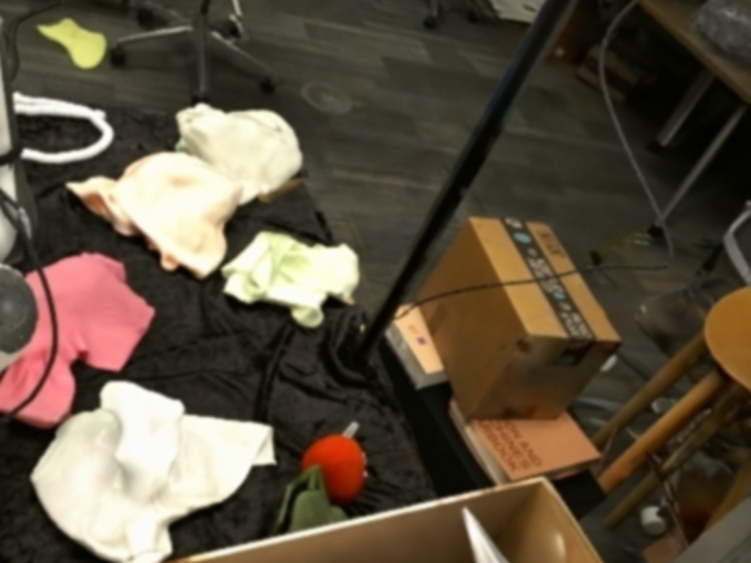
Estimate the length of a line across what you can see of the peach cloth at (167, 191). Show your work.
Real span ~ 15.9 cm
Edges: (134, 235), (195, 157)
Span in pixels = sqrt((195 - 134)**2 + (235 - 157)**2) = 99 px
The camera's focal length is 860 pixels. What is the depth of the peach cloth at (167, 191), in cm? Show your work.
Depth = focal length * real span / span in pixels = 860 * 15.9 / 99 = 138.1 cm
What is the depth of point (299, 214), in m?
1.452
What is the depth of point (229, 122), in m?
1.391
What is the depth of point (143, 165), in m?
1.324
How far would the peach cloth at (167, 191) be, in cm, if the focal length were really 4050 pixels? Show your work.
Depth = focal length * real span / span in pixels = 4050 * 15.9 / 99 = 650.5 cm
